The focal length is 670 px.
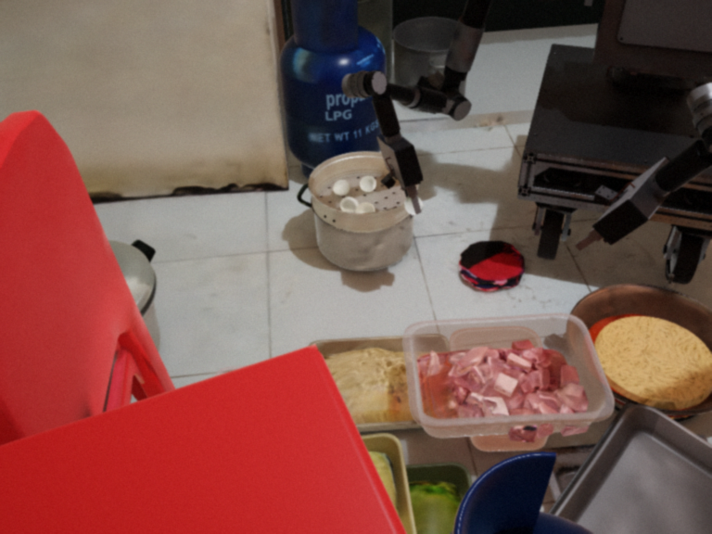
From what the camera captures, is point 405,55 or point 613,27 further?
point 405,55

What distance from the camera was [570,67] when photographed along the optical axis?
1.75m

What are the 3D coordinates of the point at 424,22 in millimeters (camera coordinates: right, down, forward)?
(229, -822, 2270)

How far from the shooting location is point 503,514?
78.1cm

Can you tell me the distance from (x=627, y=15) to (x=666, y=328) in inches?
26.91

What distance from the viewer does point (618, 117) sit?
5.122 ft

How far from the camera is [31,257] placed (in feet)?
2.29

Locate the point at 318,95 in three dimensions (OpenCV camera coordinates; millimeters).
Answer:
(-101, -460, 1812)

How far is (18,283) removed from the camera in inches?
26.09

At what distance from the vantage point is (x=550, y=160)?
1492 millimetres

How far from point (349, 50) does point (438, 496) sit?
45.33 inches

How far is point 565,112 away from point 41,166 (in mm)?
1210

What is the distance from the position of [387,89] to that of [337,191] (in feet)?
1.19

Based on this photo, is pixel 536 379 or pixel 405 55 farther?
pixel 405 55

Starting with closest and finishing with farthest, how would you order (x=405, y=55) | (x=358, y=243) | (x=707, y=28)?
(x=707, y=28) → (x=358, y=243) → (x=405, y=55)

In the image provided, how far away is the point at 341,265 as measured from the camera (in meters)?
1.77

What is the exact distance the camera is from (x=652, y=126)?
152.8cm
